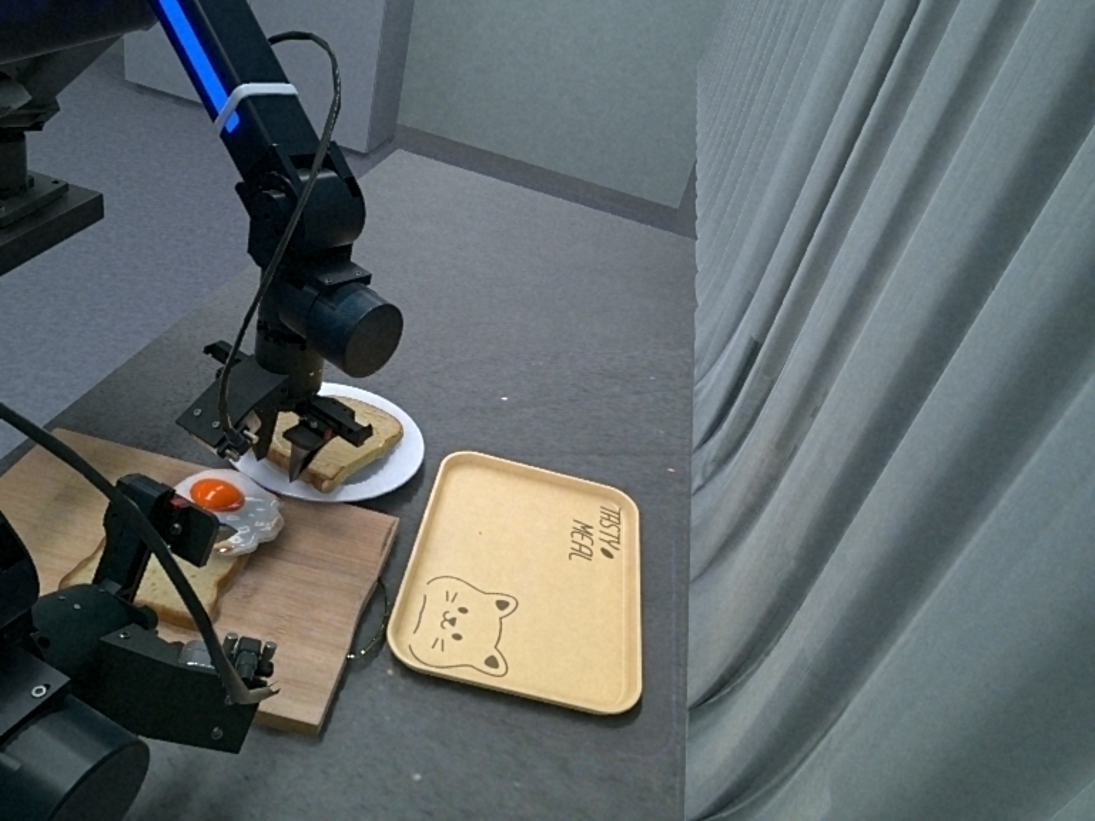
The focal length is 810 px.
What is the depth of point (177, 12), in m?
0.583
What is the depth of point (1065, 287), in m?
0.365
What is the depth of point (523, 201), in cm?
163.3
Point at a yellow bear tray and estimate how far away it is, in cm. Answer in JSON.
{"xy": [504, 592], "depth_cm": 75.0}
